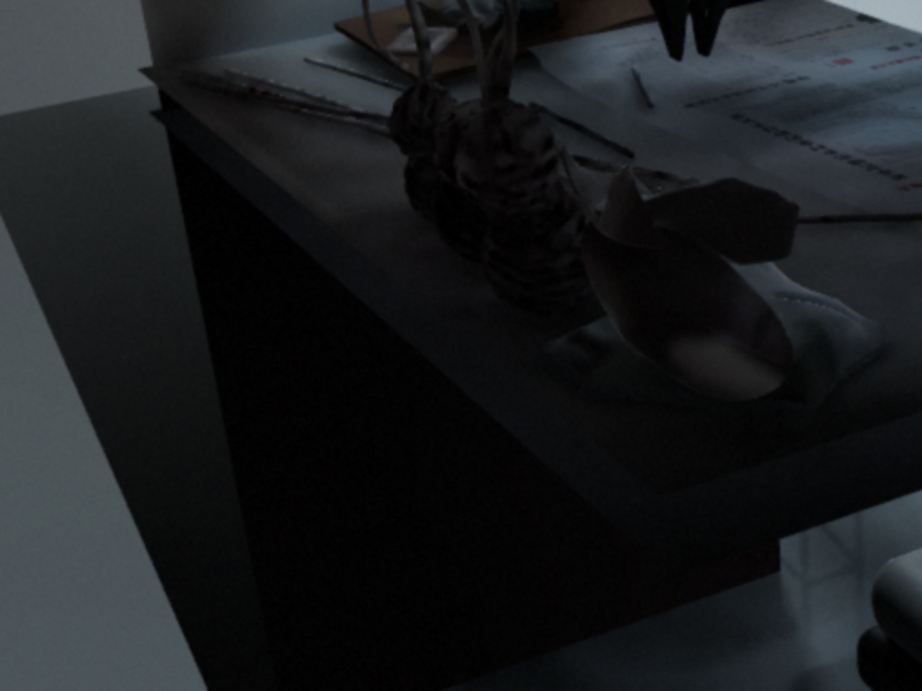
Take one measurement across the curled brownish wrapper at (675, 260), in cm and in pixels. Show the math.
Physical size ~ 7.7 cm
Edge pixels: (656, 365), (689, 185)
Size in pixels = sqrt((689 - 656)**2 + (365 - 185)**2) = 183 px
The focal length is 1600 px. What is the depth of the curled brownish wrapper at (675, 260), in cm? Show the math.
Distance = focal length * physical size / size in pixels = 1600 * 7.7 / 183 = 67.3 cm
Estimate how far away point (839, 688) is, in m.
1.697
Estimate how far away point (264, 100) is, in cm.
125.1
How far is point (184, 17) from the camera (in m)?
1.397
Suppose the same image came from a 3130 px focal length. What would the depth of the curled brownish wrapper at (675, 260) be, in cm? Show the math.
Distance = focal length * physical size / size in pixels = 3130 * 7.7 / 183 = 131.7 cm
